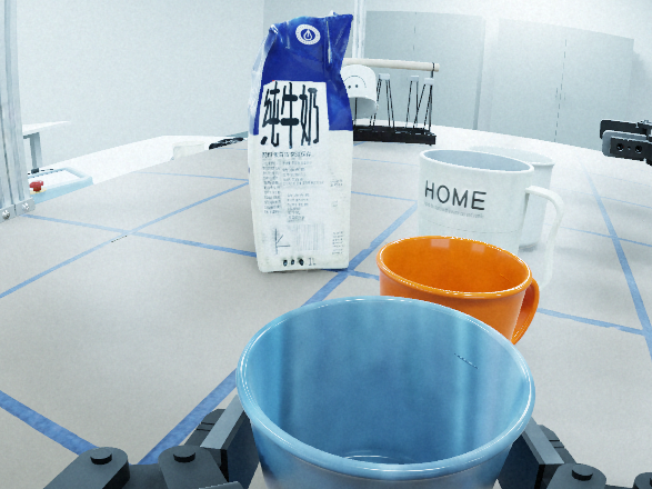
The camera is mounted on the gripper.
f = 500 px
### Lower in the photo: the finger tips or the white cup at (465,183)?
the finger tips

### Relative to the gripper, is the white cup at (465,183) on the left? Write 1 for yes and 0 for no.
0

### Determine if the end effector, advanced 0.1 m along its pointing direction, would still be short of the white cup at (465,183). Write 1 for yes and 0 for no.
1

